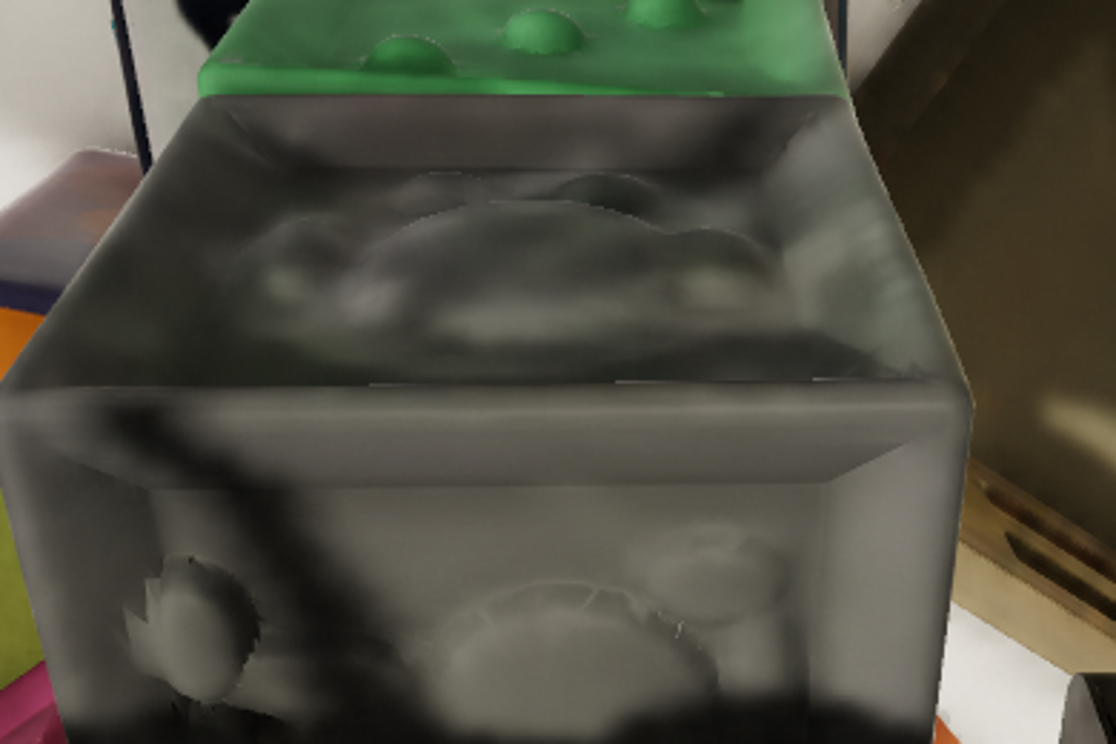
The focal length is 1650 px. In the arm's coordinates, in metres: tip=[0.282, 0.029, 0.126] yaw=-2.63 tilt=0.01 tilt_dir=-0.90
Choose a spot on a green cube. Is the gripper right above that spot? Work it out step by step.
Green cube: pixel (433, 35)
Going straight down, the gripper lands at: (501, 478)
Error right in the image ≈ -0.007 m
Error up in the image ≈ 0.034 m
Image right, in the arm's axes = (cos(yaw), sin(yaw)) = (cos(-2.63), sin(-2.63)) = (-0.872, -0.490)
Image up, in the arm's axes = (-sin(yaw), cos(yaw)) = (0.490, -0.872)
Move = error right · image right + error up · image up = -0.007 · (-0.872, -0.490) + 0.034 · (0.490, -0.872) = (0.023, -0.026) m
Goal = tip + move = (0.282, 0.029) + (0.023, -0.026) = (0.305, 0.003) m
Length of the move = √(0.023² + (-0.026)²) = 0.035 m
Lined up (within 0.02 m)? 0.035 ≥ 0.02, so no
